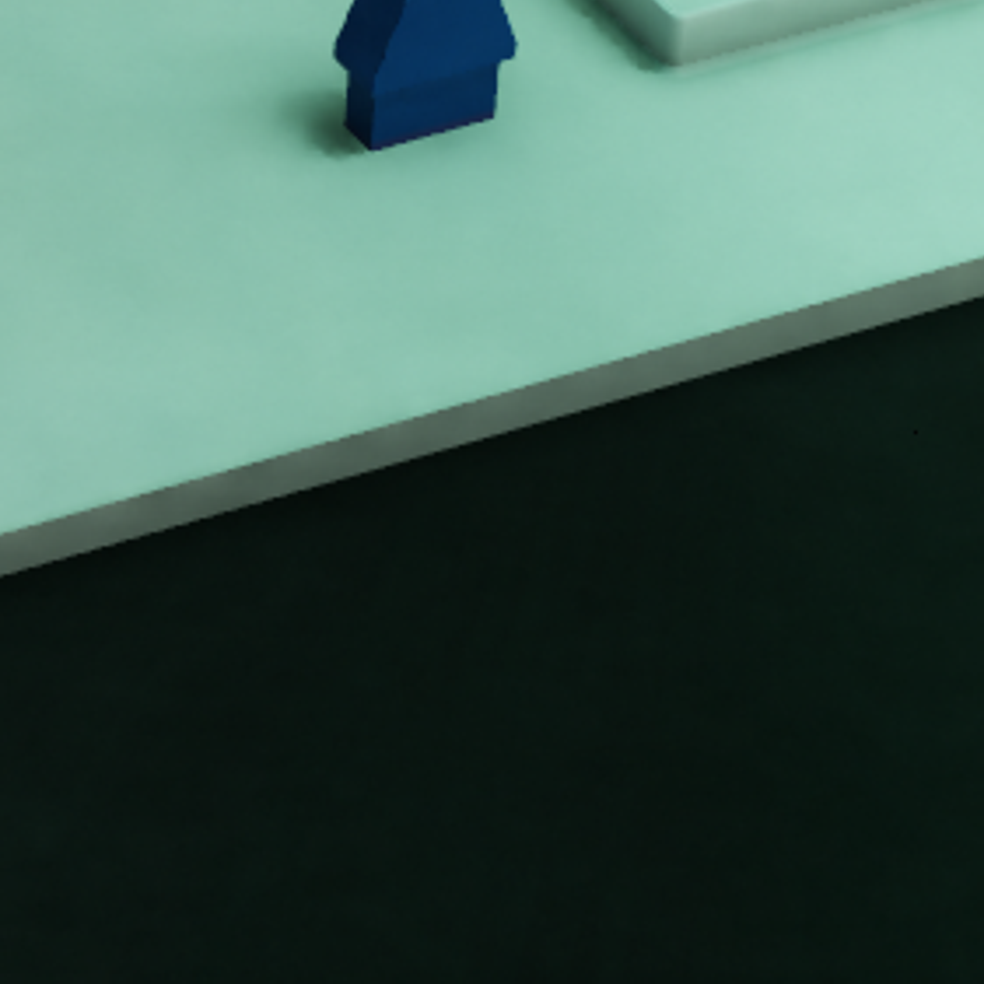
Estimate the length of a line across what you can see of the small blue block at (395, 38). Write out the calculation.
Actual size ≈ 2.2 cm
Opposite edges: (332, 56), (503, 10)
Size in pixels = √((503 - 332)² + (56 - 10)²) = 177 px
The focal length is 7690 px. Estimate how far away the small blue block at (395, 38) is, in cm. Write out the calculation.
Depth = focal length · actual size / size in pixels = 7690 · 2.2 / 177 = 95.6 cm
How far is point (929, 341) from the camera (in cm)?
93.4
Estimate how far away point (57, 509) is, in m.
0.88
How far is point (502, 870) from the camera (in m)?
0.84
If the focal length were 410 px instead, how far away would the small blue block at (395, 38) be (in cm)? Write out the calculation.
Depth = focal length · actual size / size in pixels = 410 · 2.2 / 177 = 5.1 cm
